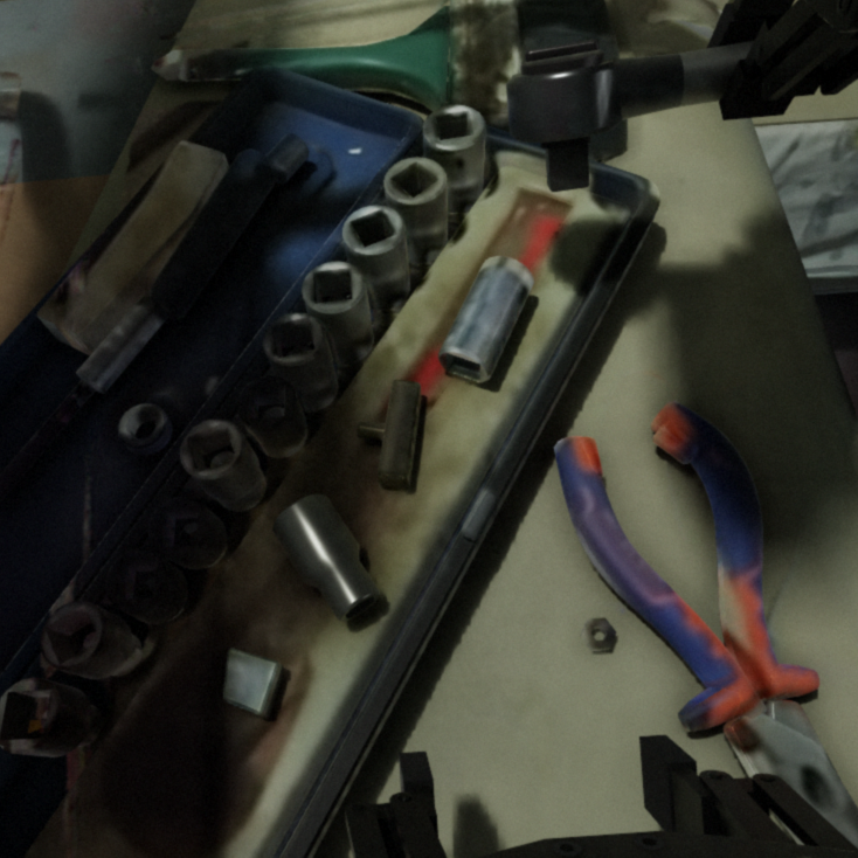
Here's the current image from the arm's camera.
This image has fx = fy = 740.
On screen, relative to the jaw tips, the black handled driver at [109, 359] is higher.
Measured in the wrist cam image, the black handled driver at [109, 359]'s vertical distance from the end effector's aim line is 12.0 cm up.
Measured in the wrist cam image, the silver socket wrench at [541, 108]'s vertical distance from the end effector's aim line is 18.5 cm up.
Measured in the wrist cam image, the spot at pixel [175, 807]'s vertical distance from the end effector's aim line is 2.2 cm down.
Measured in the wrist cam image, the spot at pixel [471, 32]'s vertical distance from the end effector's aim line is 29.4 cm up.
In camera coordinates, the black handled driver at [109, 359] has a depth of 29.2 cm.
